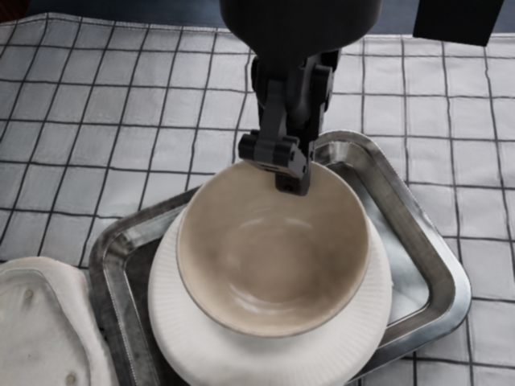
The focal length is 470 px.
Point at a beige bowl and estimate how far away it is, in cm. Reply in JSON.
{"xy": [235, 263], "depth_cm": 32.6}
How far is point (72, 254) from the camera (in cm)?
39.3
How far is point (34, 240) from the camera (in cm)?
40.2
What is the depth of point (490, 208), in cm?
37.8
